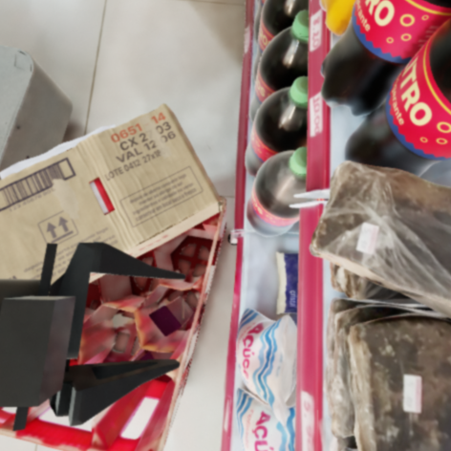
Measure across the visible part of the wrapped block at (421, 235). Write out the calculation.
Real span ≈ 8.6 cm
Endpoints: (402, 294), (438, 184)
Span in pixels = √((438 − 402)² + (294 − 184)²) = 116 px
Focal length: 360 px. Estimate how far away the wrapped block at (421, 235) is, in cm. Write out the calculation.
Depth = focal length × real span / span in pixels = 360 × 8.6 / 116 = 26.7 cm
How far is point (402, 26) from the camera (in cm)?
25.5
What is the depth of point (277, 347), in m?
0.53
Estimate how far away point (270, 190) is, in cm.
48.4
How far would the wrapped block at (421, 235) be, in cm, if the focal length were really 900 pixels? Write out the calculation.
Depth = focal length × real span / span in pixels = 900 × 8.6 / 116 = 66.7 cm
